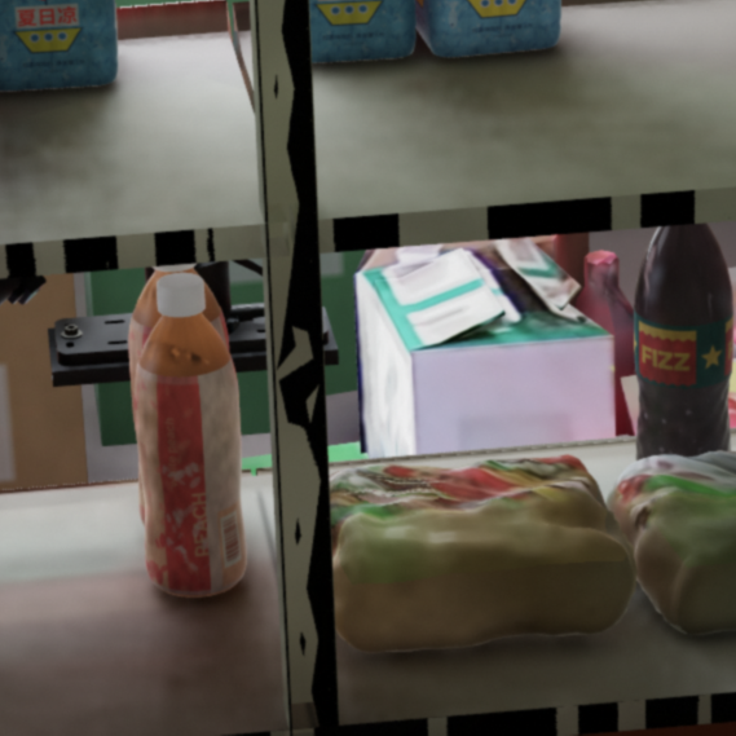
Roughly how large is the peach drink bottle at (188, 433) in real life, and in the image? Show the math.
Physical size ≈ 18.4 cm
Opposite edges: (182, 316), (197, 597)
Size in pixels = √((197 − 182)² + (597 − 316)²) = 281 px
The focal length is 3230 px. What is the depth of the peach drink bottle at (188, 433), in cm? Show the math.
Depth = focal length × physical size / size in pixels = 3230 × 18.4 / 281 = 211.5 cm
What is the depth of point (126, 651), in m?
1.987
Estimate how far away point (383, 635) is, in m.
1.943
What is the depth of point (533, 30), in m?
2.020
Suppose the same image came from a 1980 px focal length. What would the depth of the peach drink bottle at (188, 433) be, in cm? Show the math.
Depth = focal length × physical size / size in pixels = 1980 × 18.4 / 281 = 129.7 cm
